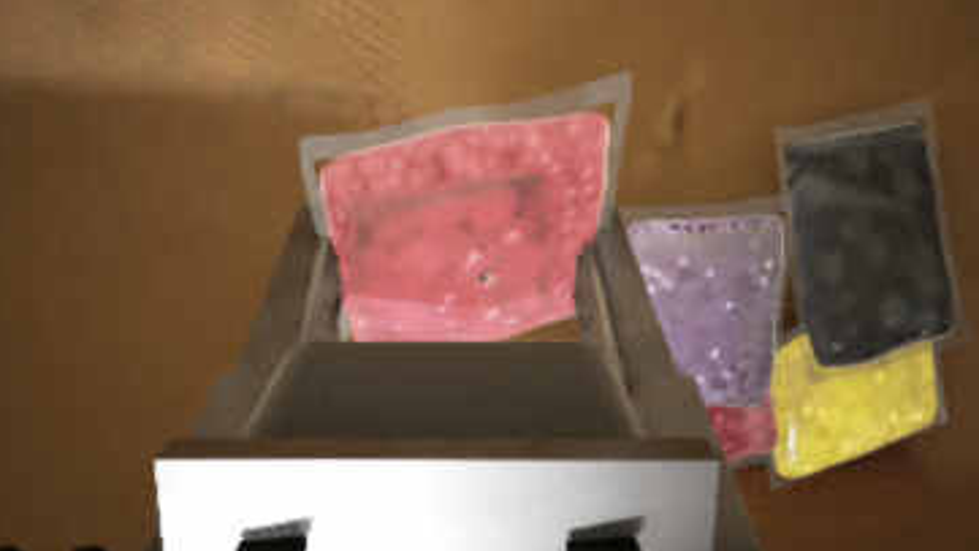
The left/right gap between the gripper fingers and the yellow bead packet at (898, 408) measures 12 cm to the right.
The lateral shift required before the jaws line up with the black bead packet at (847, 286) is 10 cm to the right.
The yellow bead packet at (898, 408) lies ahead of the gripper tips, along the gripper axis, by 3 cm.
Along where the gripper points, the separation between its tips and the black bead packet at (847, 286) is 5 cm.
